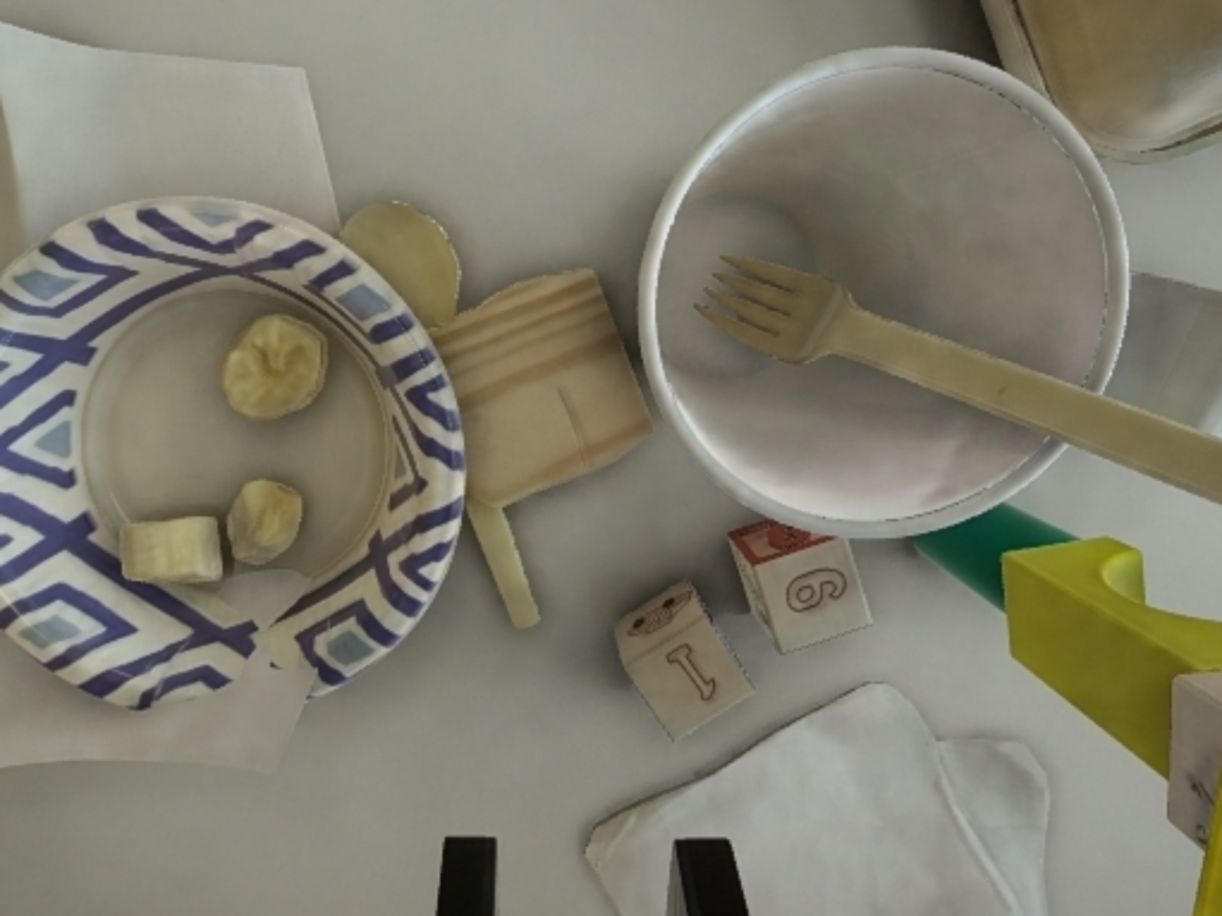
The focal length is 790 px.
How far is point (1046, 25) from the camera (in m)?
0.20
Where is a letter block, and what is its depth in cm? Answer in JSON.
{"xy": [675, 668], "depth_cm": 23.9}
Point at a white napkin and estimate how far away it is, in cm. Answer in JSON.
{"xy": [1005, 819], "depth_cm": 27.8}
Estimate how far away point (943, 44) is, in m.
0.25
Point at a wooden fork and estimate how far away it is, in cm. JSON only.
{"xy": [828, 300], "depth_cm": 20.8}
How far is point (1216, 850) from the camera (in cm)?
11.3
